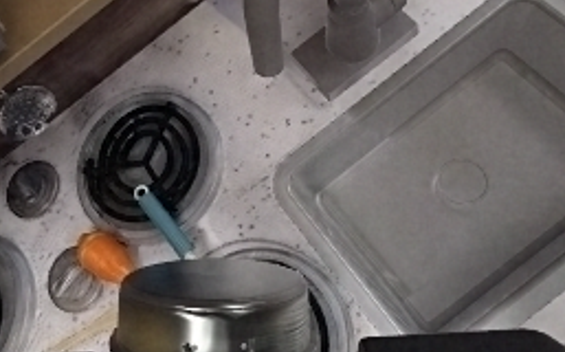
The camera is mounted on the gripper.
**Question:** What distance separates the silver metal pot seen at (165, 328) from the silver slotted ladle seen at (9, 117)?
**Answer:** 28.7cm

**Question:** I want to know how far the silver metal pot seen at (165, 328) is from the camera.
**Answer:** 20.1cm

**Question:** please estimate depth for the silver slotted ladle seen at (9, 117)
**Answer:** 39.4cm

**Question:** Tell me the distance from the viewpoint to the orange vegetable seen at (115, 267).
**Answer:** 38.0cm

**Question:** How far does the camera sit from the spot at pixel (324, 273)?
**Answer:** 37.5cm

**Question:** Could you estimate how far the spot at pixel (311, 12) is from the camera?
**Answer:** 43.3cm

